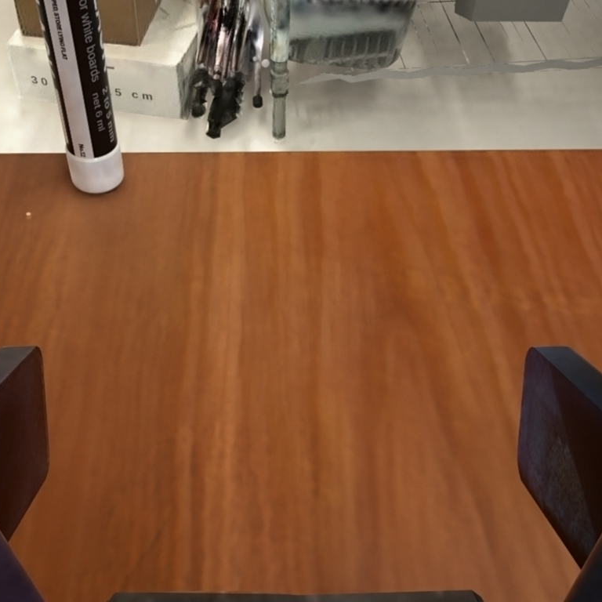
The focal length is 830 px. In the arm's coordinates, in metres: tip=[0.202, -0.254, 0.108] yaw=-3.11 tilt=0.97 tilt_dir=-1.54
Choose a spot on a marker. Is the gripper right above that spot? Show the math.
Marker: at (73, 42)
Going straight down, the gripper lands at: (277, 577)
Gap right in the picture ≈ -0.060 m
Gap up in the picture ≈ 0.136 m
Picture right, in the arm's axes = (cos(yaw), sin(yaw)) = (cos(-3.11), sin(-3.11)) = (-1.000, -0.032)
Picture up, in the arm's axes = (-sin(yaw), cos(yaw)) = (0.032, -1.000)
Move = gap right × picture right + gap up × picture up = -0.060 × (-1.000, -0.032) + 0.136 × (0.032, -1.000) = (0.064, -0.134) m
Target = tip + move = (0.202, -0.254) + (0.064, -0.134) = (0.266, -0.388) m
Length of the move = √(0.064² + (-0.134)²) = 0.148 m
Lined up (within 0.02 m)? 0.148 ≥ 0.02, so no
